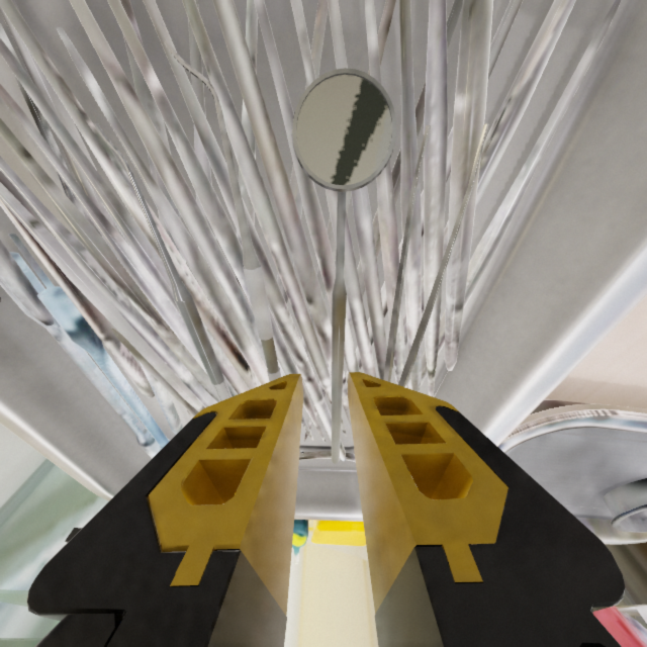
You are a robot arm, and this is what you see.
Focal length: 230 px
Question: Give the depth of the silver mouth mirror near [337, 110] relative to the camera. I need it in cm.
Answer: 4.8 centimeters

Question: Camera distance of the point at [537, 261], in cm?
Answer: 7.3 centimeters

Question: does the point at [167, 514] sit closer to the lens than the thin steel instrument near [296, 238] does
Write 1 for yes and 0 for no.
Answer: 1

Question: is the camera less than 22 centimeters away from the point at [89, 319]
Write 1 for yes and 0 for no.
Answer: 1

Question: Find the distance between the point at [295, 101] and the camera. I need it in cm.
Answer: 5.8 centimeters

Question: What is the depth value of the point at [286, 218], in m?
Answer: 0.064 meters

